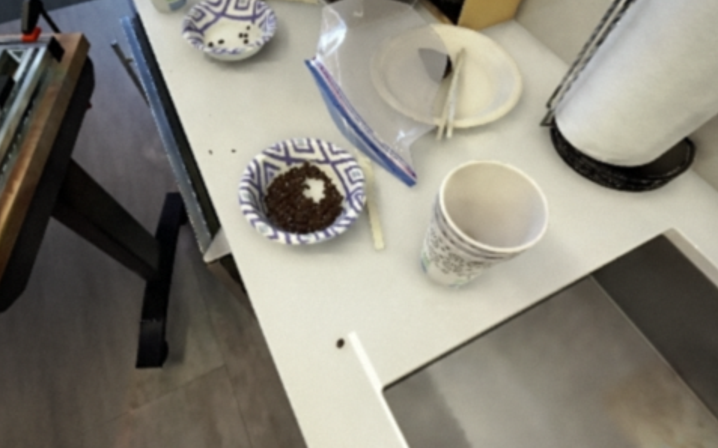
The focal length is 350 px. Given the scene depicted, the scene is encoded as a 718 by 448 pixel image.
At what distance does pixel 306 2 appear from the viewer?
0.645 meters

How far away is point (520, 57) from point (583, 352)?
0.472m

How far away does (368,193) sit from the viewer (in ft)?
1.504

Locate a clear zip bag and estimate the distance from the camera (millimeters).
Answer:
[365,98], 472 millimeters

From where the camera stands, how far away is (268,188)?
44.5 cm

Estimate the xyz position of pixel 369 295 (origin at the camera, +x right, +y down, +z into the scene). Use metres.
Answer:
(0.010, 0.080, 0.400)

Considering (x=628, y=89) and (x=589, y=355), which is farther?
(x=589, y=355)

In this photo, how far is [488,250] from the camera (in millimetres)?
284

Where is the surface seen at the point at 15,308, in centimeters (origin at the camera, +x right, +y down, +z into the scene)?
(-122.1, 30.2, 115.5)

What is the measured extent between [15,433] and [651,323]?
63.47 inches

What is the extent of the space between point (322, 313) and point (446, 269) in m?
0.139

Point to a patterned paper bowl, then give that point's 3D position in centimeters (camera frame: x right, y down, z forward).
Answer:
(250,188), at (-13.2, -4.2, 41.6)

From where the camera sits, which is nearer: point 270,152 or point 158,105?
point 270,152

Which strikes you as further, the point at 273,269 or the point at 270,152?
the point at 270,152

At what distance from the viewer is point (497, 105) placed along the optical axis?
525 mm

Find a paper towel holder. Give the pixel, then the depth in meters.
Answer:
(654, 179), 0.465 meters

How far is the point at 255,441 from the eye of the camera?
104.4 centimetres

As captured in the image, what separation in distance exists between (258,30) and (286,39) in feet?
0.179

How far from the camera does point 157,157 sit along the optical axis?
1.495 metres

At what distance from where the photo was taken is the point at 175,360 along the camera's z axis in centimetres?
112.6
